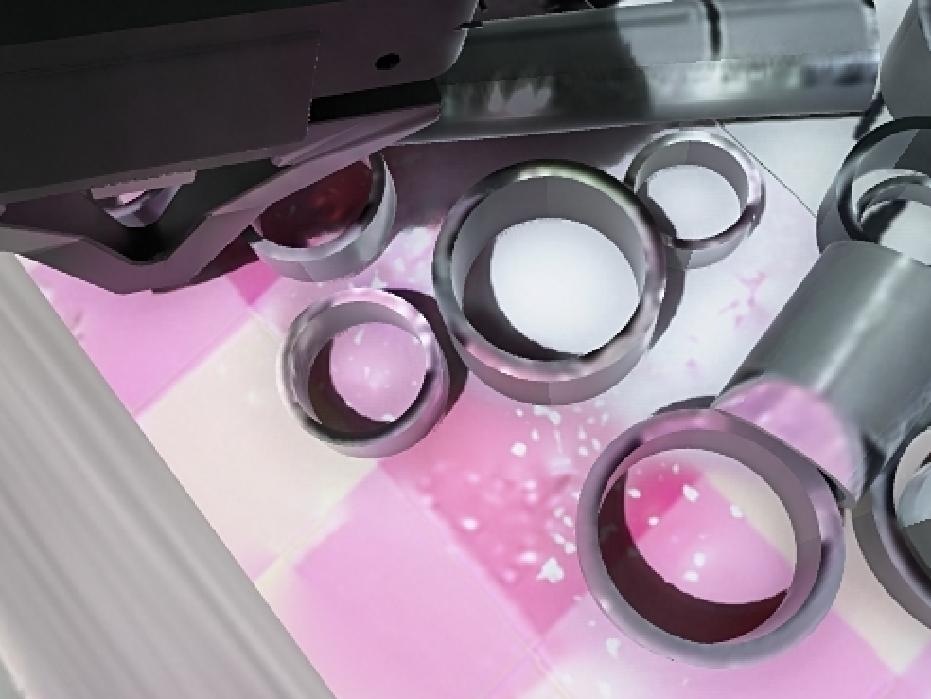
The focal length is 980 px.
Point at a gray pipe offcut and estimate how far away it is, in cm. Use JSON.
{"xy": [861, 385], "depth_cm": 12.9}
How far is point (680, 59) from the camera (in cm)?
15.5
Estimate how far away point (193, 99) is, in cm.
8.5
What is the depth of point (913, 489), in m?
0.140
